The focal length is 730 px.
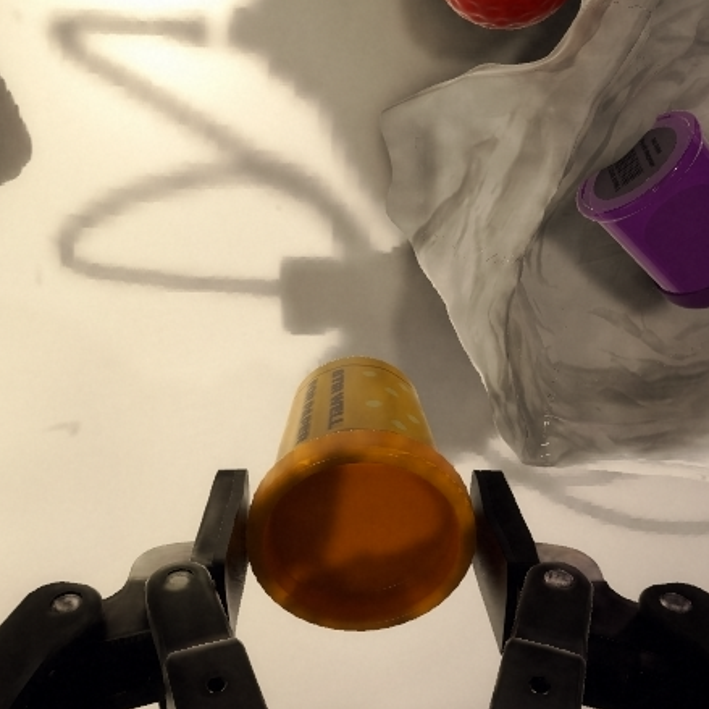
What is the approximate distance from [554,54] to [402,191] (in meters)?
0.07

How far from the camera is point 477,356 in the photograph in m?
0.25

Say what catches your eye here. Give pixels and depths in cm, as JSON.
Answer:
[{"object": "purple container", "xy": [669, 176], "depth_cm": 23.4}]

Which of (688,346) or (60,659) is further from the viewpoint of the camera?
(688,346)

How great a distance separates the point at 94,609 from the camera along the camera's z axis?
0.12 m

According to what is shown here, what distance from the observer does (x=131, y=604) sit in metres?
0.13

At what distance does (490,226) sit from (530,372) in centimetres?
5.8

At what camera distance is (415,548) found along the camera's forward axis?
17.1cm

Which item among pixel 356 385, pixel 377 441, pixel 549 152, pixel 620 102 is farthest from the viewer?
pixel 620 102

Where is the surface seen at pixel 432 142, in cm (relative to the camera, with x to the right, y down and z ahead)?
(2.8, -7.6, 26.4)

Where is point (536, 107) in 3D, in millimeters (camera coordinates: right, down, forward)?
(56, -76, 226)

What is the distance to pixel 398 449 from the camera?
152mm

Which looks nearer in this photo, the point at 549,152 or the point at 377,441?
the point at 377,441

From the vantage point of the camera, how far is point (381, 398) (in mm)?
179

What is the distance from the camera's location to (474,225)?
0.25 meters

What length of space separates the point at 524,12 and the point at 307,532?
0.17 m

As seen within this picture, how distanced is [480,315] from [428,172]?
0.210ft

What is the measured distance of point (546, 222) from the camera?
0.29 metres
